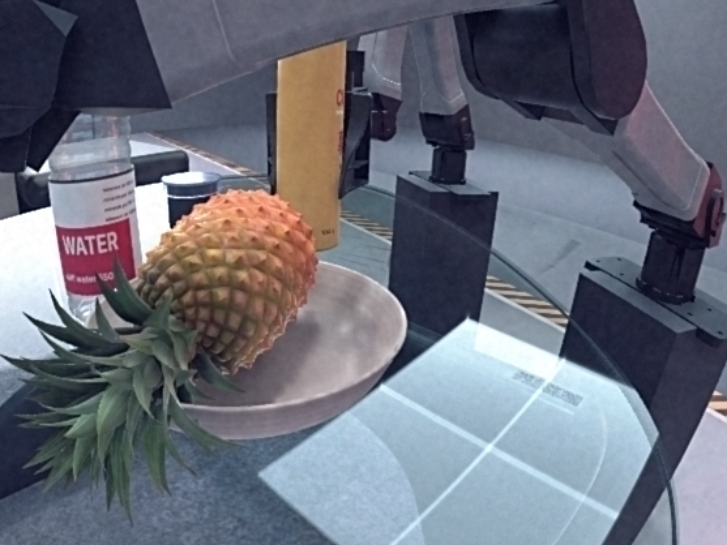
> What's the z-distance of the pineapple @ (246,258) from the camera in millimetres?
238 millimetres
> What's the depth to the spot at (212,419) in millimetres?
199 millimetres
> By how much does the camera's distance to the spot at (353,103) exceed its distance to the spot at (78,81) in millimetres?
397 millimetres
